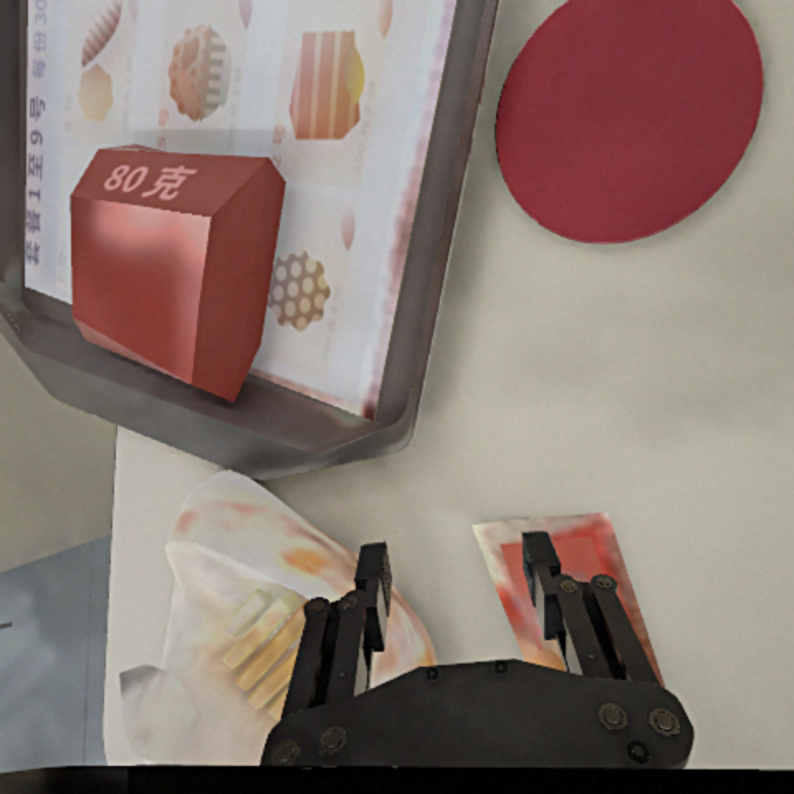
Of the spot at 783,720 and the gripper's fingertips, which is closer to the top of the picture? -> the gripper's fingertips
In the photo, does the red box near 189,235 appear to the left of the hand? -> yes
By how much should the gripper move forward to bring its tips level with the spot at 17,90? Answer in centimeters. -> 20.2 cm
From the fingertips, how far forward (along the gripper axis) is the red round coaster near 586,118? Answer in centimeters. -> 6.8 cm
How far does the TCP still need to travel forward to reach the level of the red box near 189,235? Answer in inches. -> 3.3 in
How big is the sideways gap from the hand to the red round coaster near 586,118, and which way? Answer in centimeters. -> right 5.0 cm
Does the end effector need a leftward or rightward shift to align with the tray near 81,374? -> left
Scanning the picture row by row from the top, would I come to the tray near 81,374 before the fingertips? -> yes
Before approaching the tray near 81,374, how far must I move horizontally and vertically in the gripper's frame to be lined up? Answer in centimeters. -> left 20.6 cm, then up 2.0 cm
